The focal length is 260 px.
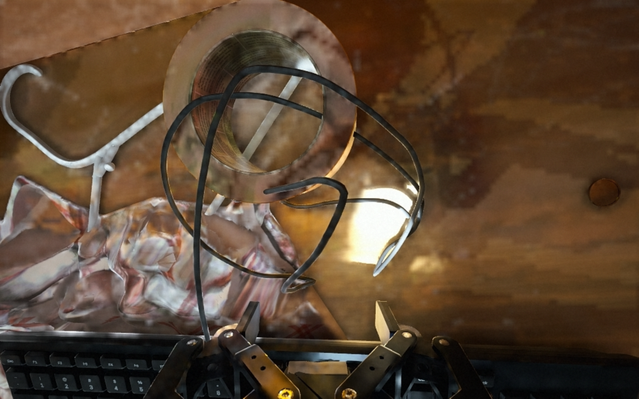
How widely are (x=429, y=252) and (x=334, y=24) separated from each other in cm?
18.1

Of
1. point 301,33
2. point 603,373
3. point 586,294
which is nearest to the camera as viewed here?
point 301,33

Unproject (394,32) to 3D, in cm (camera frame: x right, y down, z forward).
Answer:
(5.2, -11.7, 18.5)

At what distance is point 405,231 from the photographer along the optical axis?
18.3 cm

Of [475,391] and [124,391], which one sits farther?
[124,391]

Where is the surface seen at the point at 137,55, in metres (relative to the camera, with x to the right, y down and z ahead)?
(-0.148, -0.117, 0.214)

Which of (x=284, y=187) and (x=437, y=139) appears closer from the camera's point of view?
(x=284, y=187)

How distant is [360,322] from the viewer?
21.0cm

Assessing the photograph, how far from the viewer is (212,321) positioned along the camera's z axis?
0.641 feet

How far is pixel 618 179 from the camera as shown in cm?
17.4

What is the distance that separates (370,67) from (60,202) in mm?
287

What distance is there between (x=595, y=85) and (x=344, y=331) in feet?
0.802

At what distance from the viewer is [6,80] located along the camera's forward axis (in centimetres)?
22.6

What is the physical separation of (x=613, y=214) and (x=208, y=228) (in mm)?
284

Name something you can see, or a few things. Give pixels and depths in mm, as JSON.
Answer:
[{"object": "white hanger", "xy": [105, 157], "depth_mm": 219}, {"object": "black cable", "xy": [344, 93], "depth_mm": 126}]

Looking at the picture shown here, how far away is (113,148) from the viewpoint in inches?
8.58

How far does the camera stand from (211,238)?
19.8cm

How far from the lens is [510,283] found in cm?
19.0
